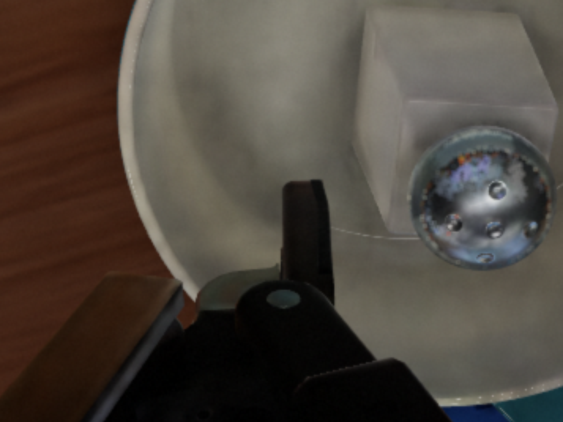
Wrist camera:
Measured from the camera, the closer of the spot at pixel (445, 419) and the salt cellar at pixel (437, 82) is the spot at pixel (445, 419).
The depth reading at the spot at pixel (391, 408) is 0.098 m.
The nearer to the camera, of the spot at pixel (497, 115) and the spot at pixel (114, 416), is the spot at pixel (114, 416).
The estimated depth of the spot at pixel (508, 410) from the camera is 0.213 m.
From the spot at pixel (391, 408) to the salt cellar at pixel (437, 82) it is 0.100 m.
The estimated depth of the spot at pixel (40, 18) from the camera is 0.235 m.
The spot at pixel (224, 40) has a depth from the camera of 0.233 m.
